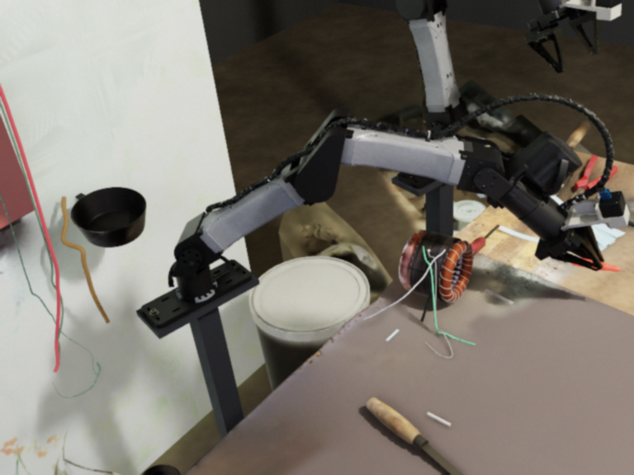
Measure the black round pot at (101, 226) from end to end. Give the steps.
Physical span ~ 14.6 cm
Edges: (70, 217), (145, 217)
Span in pixels = 145 - 70 = 75 px
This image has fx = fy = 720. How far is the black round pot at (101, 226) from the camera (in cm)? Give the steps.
Depth = focal length * physical span / span in pixels = 720 * 14.6 / 75 = 140.2 cm
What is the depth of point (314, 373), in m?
1.118
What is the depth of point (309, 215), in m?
2.330
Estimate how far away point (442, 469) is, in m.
0.952
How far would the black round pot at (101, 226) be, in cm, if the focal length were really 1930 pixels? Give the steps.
Depth = focal length * physical span / span in pixels = 1930 * 14.6 / 75 = 375.7 cm
